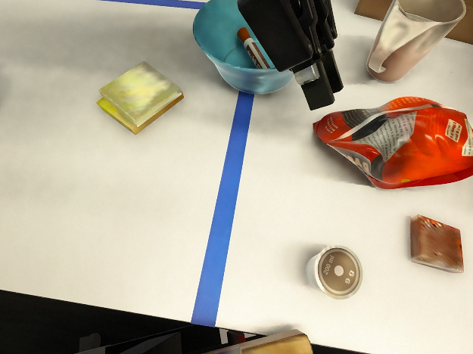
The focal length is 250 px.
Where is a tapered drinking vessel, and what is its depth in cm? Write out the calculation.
Position in the image: (403, 51)
Edges: (389, 9), (430, 50)
Size in pixels = sqrt((430 - 389)^2 + (50 - 9)^2) = 58 px
Physical size: about 7.6 cm
Distance from the camera = focal length * physical size / size in pixels = 250 * 7.6 / 58 = 32.8 cm
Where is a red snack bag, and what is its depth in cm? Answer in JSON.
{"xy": [439, 149], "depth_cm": 24.0}
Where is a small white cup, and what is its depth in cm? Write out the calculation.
Position in the image: (331, 268)
Edges: (325, 293), (346, 247)
Size in pixels = sqrt((346 - 325)^2 + (293 - 247)^2) = 51 px
Physical size: about 4.6 cm
Distance from the camera = focal length * physical size / size in pixels = 250 * 4.6 / 51 = 22.5 cm
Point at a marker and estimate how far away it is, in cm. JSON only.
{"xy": [259, 58], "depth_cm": 36.6}
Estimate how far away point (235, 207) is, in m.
0.29
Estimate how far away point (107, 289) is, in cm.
25.3
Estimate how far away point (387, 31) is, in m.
0.30
